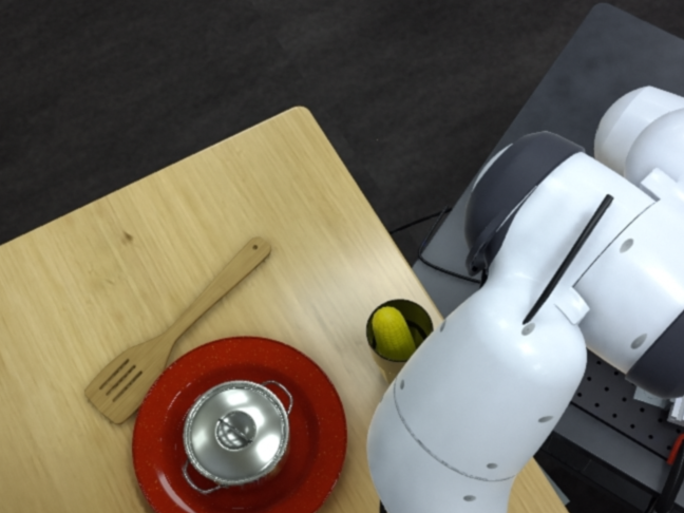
[request] How far apart are the wooden utensil @ <145, 357> and the surface at <483, 272> in real space, point to point?
[reply] I get 2 ft.
[request] Q: distance between the surface at <268, 345> and the surface at <473, 349>?
[reply] Estimated: 2 ft.
[request] What depth would a depth sensor at the camera report for the silver metal pot @ <254, 486>?
[reply] Depth: 4 ft.
[request] Is the camera closer to the silver pot lid @ <232, 419> than to the surface at <184, 216>?
[reply] Yes
[request] Could you check if the wooden utensil @ <145, 357> is closer to the camera than 9 ft?
[reply] Yes
